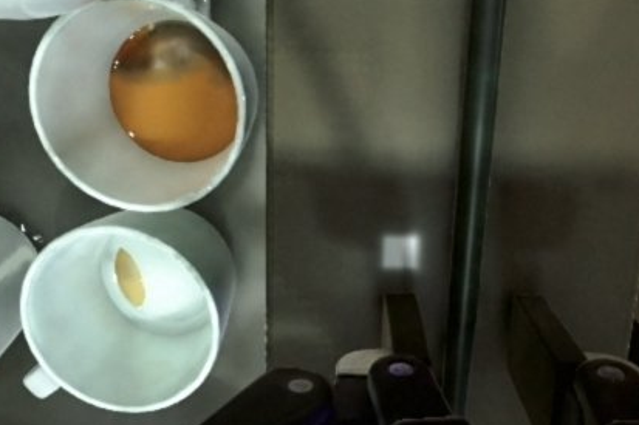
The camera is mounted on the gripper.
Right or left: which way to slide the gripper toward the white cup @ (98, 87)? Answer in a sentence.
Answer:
With the gripper as reference, the white cup @ (98, 87) sits to the left.
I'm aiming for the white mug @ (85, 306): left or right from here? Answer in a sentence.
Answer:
Horizontally, the white mug @ (85, 306) is offset from the gripper to the left.
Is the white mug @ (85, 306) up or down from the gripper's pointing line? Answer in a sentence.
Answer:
In gripper coordinates, the vertical direction toward the white mug @ (85, 306) is down.
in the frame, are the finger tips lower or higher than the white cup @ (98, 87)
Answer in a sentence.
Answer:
The finger tips are lower in the frame.
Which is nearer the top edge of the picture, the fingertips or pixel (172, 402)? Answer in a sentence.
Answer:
The fingertips are nearer the top of the picture than pixel (172, 402).
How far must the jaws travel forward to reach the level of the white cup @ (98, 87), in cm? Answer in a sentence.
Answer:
Along where the gripper points, the separation between its tips and the white cup @ (98, 87) is 16.5 cm.
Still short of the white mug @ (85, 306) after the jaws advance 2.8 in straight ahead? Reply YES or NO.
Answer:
YES
